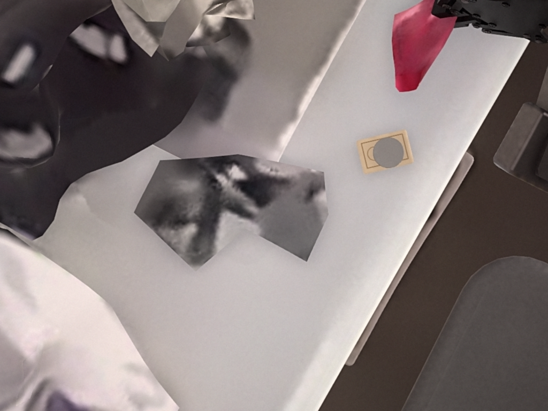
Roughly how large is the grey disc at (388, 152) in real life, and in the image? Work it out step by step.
Real size ≈ 2.3 cm
Endpoints: (373, 152), (404, 152)
Apparent size = 404 - 373 = 31 px
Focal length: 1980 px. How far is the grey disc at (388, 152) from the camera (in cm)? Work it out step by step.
Distance = focal length · real size / apparent size = 1980 · 2.3 / 31 = 146.9 cm
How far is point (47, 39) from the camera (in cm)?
137.6
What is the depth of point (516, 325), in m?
1.905
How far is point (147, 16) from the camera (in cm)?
126.9
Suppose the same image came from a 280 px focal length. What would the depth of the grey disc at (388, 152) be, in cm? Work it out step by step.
Distance = focal length · real size / apparent size = 280 · 2.3 / 31 = 20.8 cm
